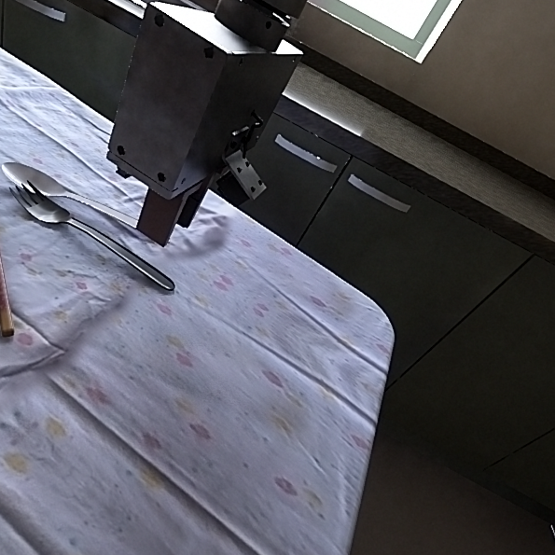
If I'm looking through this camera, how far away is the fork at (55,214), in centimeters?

33.9

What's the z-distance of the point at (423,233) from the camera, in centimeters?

85.1

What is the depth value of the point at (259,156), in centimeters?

82.7

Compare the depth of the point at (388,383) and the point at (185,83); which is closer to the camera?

point at (185,83)

